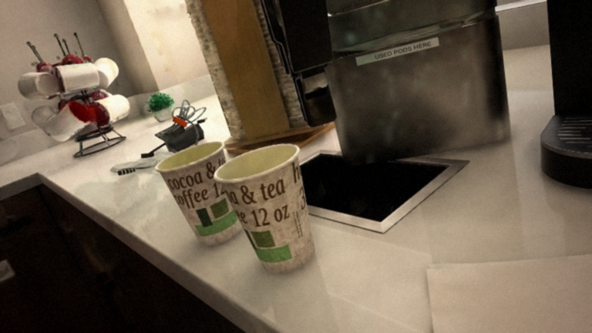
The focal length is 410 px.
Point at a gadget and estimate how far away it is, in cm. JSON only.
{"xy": [174, 133], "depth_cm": 107.0}
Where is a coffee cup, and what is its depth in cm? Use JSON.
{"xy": [269, 203], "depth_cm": 38.1}
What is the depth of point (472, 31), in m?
0.512
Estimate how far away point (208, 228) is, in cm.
50.6
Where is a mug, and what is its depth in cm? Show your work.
Location: (36, 82)
Endpoints: (17, 86), (60, 86)
Apparent size = 60 - 17 = 43 px
Real size ≈ 12.9 cm
Distance = focal length * real size / apparent size = 410 * 12.9 / 43 = 123.0 cm
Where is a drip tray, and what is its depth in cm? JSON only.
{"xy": [570, 166], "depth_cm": 40.3}
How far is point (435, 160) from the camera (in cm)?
56.2
